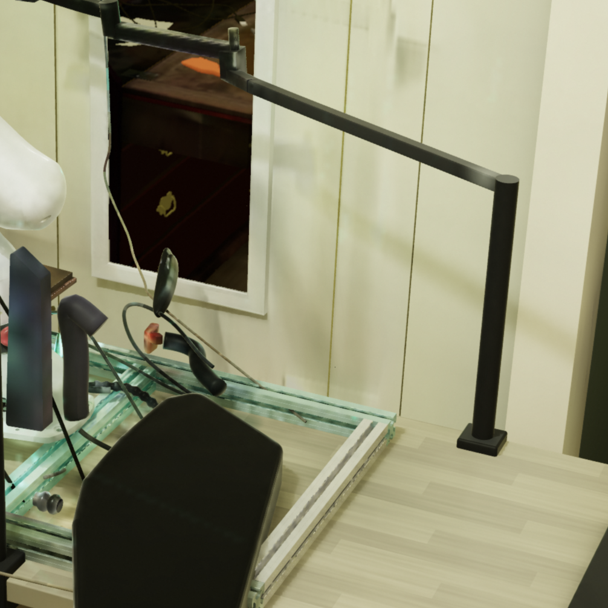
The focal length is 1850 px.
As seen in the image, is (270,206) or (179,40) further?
(270,206)

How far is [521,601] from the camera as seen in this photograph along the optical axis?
7.480 ft

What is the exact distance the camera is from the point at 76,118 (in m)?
3.48

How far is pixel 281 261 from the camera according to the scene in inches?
133.82

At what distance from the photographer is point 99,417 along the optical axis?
256.6 cm

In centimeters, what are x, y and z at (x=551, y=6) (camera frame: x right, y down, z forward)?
(39.6, -47.6, 295.8)

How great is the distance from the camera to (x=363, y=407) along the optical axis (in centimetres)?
263.1

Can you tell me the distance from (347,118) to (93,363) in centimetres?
52.9

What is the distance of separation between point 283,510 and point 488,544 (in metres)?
0.27

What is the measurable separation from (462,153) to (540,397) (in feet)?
1.49

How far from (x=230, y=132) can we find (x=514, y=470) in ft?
3.34

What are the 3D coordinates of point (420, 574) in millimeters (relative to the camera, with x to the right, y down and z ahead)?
(147, 340, 2322)

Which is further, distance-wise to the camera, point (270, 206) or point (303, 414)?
point (270, 206)

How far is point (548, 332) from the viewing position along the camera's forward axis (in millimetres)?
3190

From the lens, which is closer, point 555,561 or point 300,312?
point 555,561

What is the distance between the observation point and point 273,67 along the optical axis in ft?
10.60

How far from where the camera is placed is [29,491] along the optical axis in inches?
94.47

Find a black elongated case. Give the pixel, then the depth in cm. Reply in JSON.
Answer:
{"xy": [220, 476], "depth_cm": 238.0}
